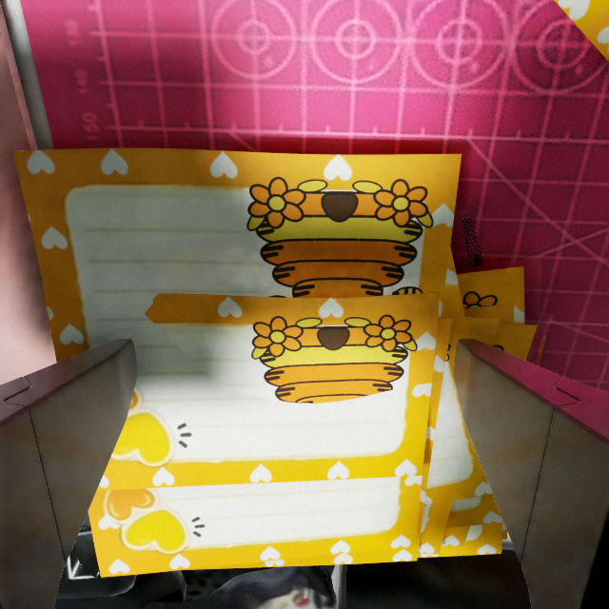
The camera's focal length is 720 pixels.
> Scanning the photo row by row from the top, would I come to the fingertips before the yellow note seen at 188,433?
yes
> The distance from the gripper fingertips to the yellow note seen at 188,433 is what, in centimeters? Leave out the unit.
4.2
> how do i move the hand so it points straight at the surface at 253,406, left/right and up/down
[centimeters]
left: 1.1 and down: 2.2
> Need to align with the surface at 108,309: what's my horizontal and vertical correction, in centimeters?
left: 4.6 and up: 0.7
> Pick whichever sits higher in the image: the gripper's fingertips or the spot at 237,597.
the gripper's fingertips
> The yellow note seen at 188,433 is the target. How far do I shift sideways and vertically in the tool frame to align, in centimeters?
left: 2.9 and down: 3.0
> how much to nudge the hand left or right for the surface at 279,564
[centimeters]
left: 0.6
